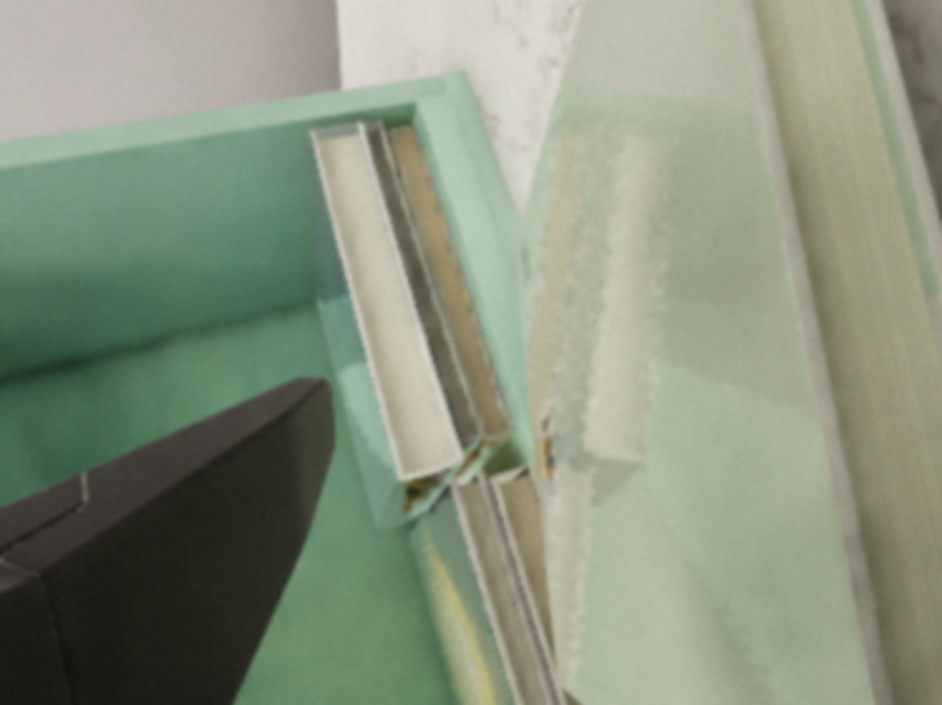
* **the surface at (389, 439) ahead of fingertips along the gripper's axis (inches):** 7
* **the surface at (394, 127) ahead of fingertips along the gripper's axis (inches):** 11
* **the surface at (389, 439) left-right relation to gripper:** left
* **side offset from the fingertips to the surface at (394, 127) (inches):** 4 left
